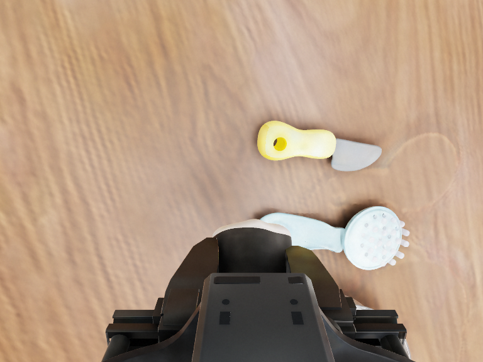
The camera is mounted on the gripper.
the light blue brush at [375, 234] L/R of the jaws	Right.
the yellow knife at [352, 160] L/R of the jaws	Right.
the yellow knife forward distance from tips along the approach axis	0.074 m.
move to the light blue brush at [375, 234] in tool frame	Right: 0.080 m, down: 0.019 m, forward: 0.061 m.
